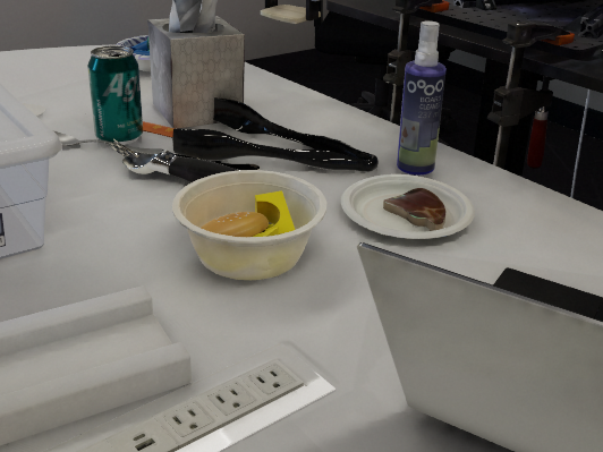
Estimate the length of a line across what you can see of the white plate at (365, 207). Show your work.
True span ≈ 15.1 cm
Edge pixels: (342, 206), (473, 206)
Span in pixels = 473 − 342 = 131 px
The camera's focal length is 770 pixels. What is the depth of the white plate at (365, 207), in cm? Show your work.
Distance = focal length × true span / span in pixels = 770 × 15.1 / 131 = 88.8 cm
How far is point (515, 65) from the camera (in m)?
0.96
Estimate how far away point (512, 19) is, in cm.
109.3
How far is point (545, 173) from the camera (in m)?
2.84
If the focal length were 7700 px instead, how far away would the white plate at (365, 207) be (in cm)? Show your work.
Distance = focal length × true span / span in pixels = 7700 × 15.1 / 131 = 887.6 cm
